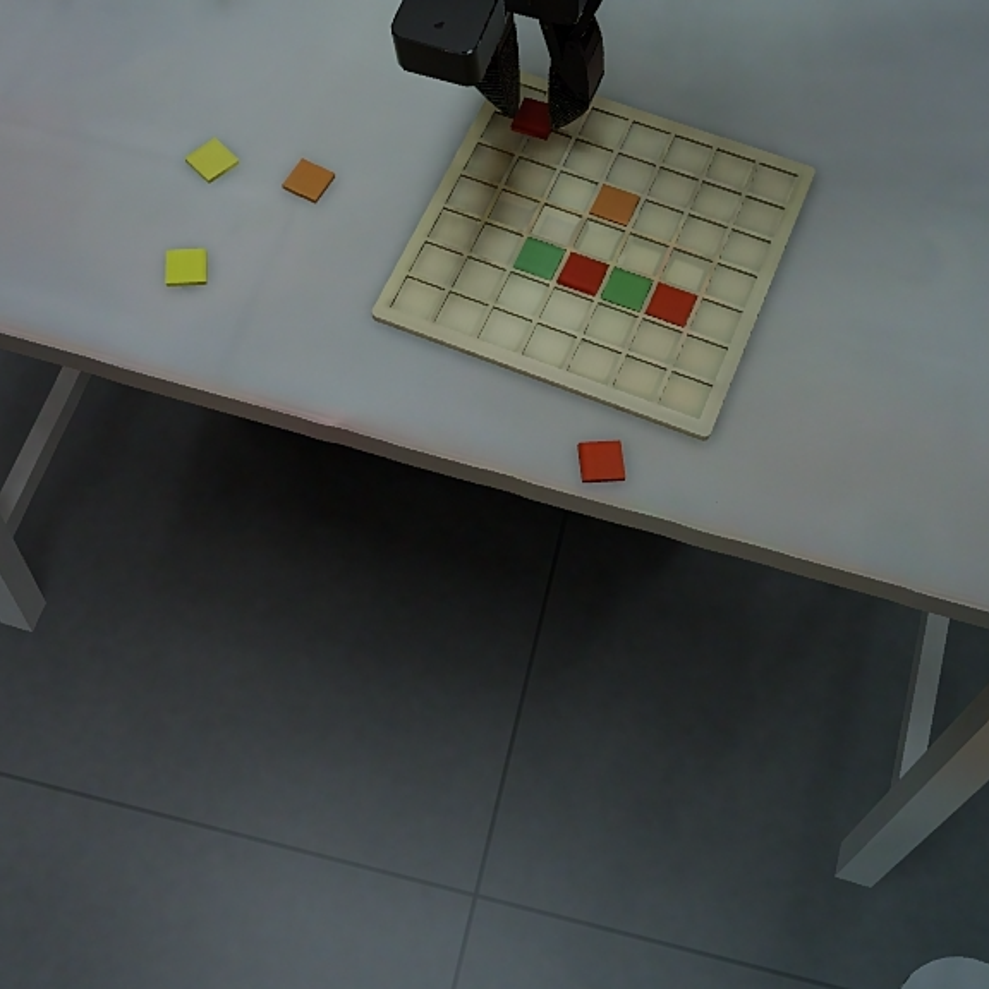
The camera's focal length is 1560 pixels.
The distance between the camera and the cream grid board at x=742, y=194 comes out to 100 centimetres.
